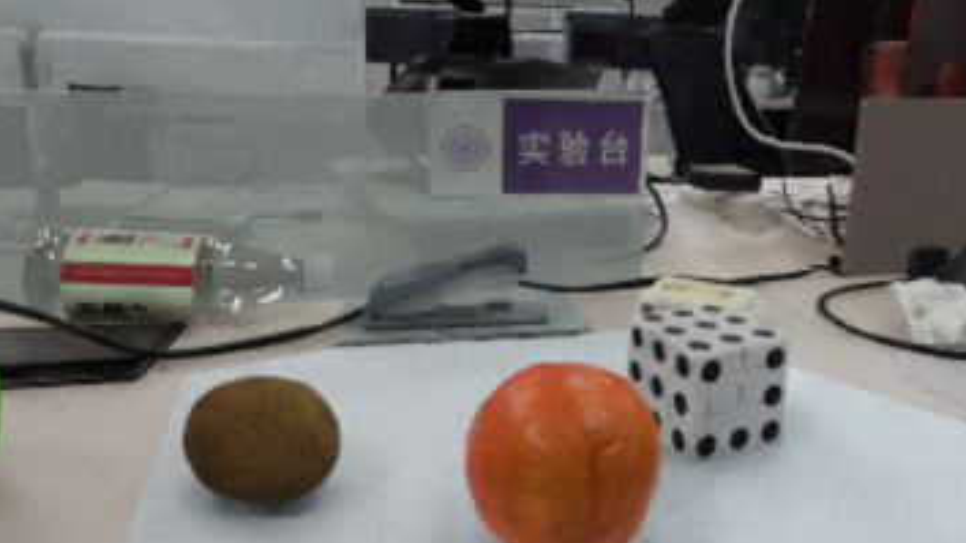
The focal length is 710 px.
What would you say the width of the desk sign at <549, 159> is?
Around 8.6 centimeters
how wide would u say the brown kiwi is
Around 6.6 centimeters
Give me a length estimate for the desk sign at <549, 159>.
Around 17.8 centimeters
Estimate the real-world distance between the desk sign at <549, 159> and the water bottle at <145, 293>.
Around 31.3 centimeters
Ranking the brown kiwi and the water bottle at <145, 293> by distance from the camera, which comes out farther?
The water bottle
